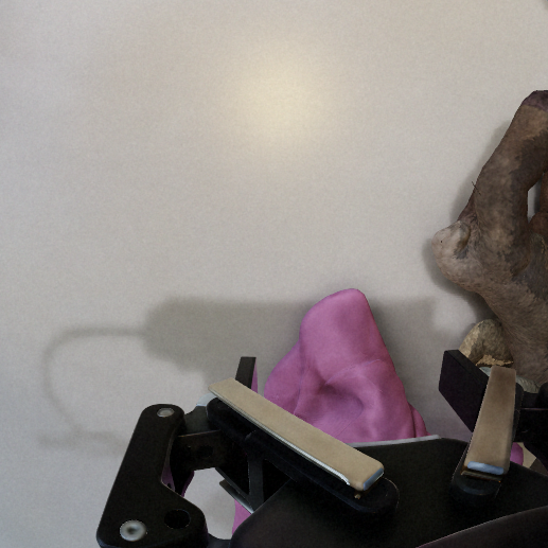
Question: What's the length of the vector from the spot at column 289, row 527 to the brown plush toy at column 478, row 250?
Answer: 6.5 inches

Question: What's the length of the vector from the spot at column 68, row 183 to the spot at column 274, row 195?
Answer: 5.2 inches

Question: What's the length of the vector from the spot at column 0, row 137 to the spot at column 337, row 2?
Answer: 9.6 inches

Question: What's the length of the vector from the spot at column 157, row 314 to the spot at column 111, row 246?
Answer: 2.0 inches

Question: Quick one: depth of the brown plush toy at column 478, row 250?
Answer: 6.7 inches

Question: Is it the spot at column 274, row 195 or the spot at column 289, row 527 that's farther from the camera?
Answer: the spot at column 274, row 195

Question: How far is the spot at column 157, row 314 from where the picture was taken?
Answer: 8.5 inches

